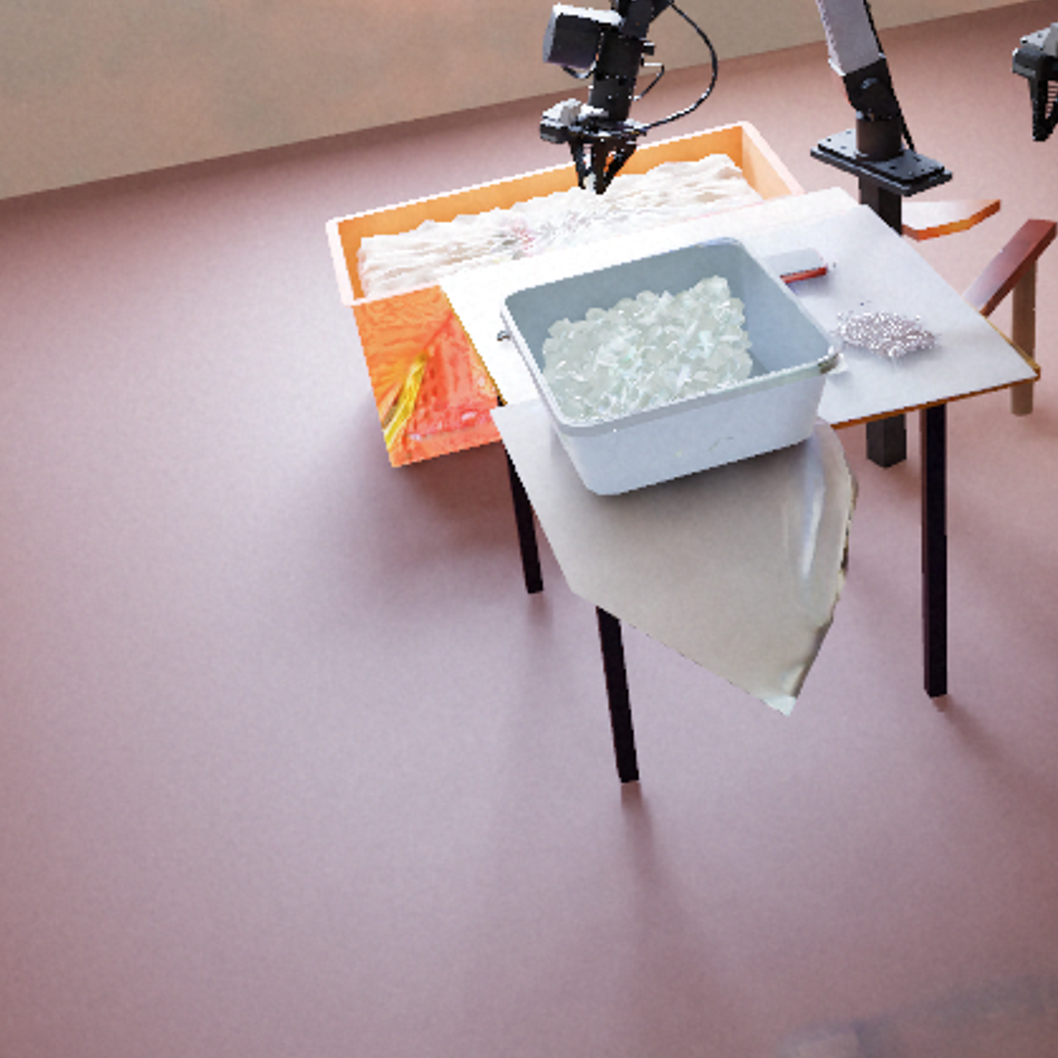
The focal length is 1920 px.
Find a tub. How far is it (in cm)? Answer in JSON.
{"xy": [720, 369], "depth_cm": 206.2}
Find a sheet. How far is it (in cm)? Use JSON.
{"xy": [680, 579], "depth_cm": 188.8}
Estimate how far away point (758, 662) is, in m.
1.762
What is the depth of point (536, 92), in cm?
441.3
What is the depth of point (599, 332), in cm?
213.8
